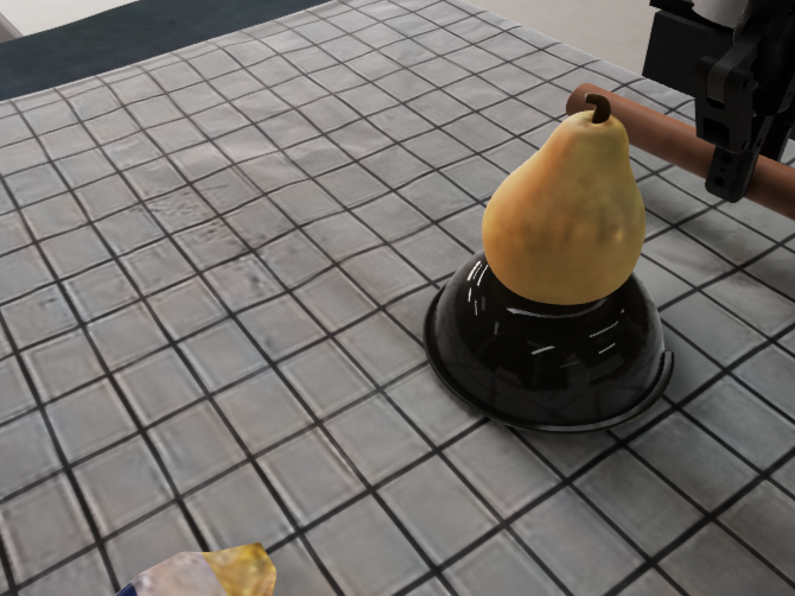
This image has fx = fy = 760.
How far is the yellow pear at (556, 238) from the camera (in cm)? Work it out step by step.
Real size ~ 8.0 cm
Endpoints: (509, 289), (629, 162)
Apparent size = sqrt((629 - 509)**2 + (289 - 162)**2) = 175 px
Distance from the camera = focal length * real size / apparent size = 760 * 8.0 / 175 = 34.7 cm
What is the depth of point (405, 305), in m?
0.442
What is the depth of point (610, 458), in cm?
35.6
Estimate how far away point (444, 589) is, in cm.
31.4
